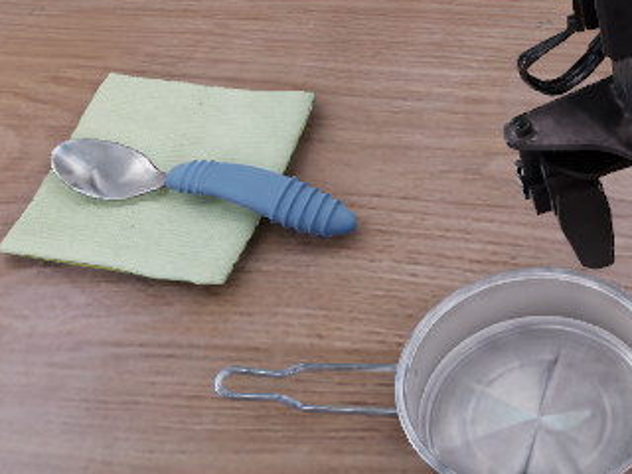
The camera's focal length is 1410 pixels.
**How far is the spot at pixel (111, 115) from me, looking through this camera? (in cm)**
65.3 centimeters

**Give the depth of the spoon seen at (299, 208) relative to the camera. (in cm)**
58.1 centimeters

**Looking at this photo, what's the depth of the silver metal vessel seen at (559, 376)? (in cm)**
52.2 centimeters

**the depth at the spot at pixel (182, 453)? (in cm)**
53.5 centimeters

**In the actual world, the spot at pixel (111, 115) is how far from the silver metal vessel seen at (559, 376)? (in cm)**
24.9 centimeters

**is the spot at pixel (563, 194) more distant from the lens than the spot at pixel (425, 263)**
Nope

